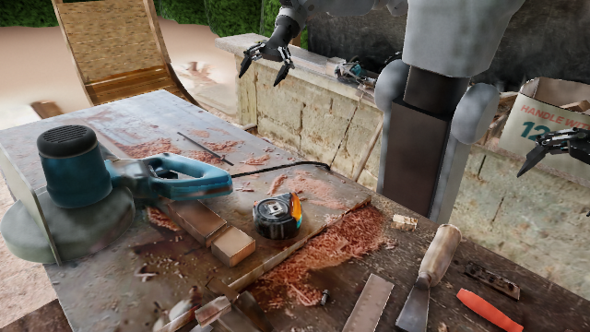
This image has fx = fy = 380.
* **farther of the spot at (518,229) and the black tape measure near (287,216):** the spot at (518,229)
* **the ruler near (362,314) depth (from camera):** 52.7 cm
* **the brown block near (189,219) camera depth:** 61.9 cm
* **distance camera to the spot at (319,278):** 58.1 cm
